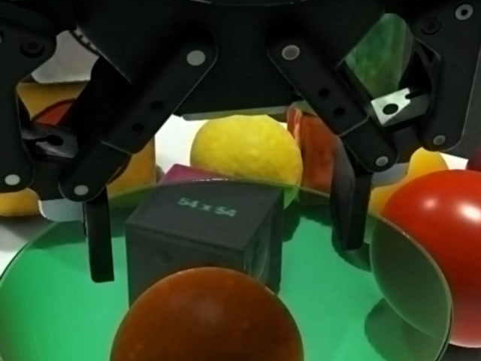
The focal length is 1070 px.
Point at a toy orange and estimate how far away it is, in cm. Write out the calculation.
Pixel: (226, 340)
Endpoints: (109, 360), (304, 360)
Size in the image = 304 - 109 = 195 px
True size ≈ 6.9 cm
Depth = focal length × true size / size in the image = 1070 × 6.9 / 195 = 37.9 cm
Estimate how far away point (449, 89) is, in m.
0.320
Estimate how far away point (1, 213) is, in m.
0.532
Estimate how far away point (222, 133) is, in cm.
52.7
